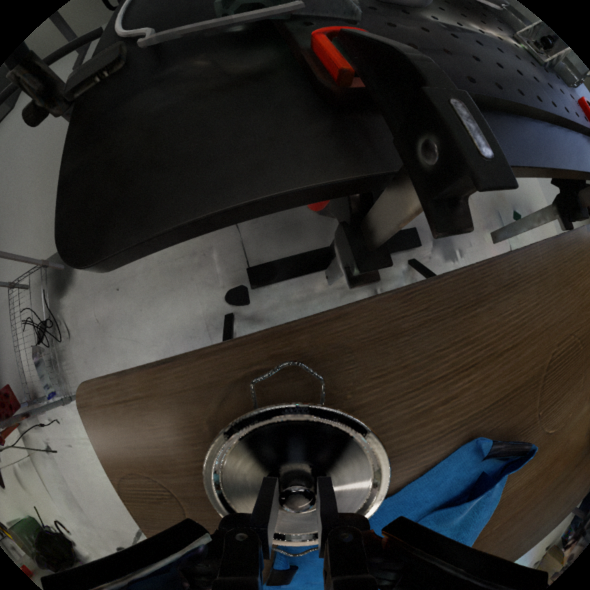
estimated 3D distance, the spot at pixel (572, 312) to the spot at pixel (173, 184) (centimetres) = 33.4
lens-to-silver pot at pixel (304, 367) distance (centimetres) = 12.4
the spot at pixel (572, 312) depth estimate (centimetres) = 15.3
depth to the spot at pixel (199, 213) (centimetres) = 9.0
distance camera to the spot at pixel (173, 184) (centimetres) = 9.1
